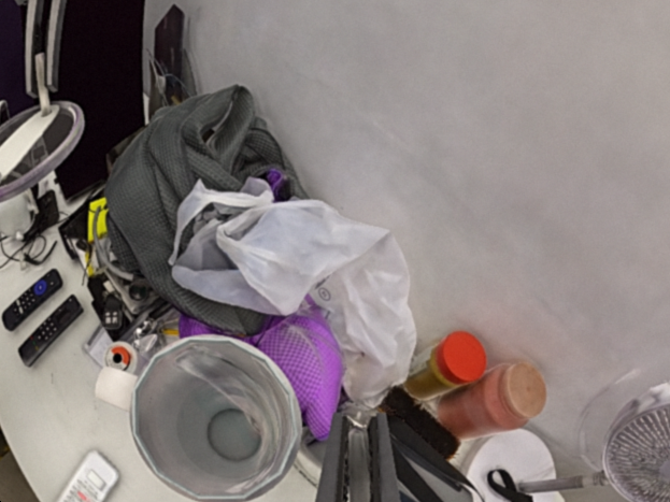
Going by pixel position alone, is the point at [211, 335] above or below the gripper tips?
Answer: above
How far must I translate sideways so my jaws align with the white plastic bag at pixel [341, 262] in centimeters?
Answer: 1.9 centimetres left
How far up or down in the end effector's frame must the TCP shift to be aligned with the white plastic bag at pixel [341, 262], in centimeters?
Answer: 2.8 centimetres up
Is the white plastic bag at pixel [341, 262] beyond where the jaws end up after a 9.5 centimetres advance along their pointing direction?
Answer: yep
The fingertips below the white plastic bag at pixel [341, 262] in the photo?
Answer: yep
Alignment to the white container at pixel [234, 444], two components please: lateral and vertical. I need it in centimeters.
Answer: 16.1 centimetres left; 20.3 centimetres down
